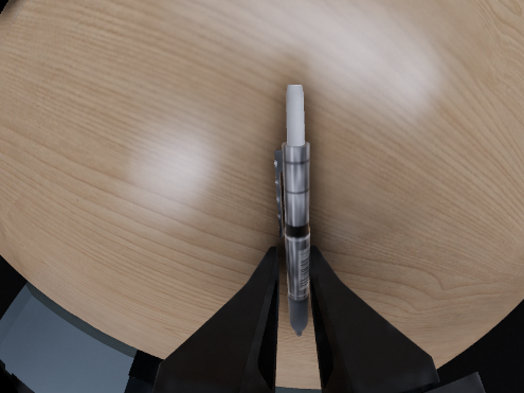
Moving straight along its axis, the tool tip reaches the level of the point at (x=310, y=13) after 0.2 inches.
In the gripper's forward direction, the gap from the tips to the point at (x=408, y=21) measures 0.2 inches.
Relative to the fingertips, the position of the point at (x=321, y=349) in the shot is lower.
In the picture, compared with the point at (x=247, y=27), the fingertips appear lower.
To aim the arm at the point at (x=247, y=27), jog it 0.6 inches left and 3.8 inches up.
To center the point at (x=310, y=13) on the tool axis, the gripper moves 0.2 inches right and 3.9 inches up.
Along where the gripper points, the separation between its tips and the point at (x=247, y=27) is 0.2 inches.
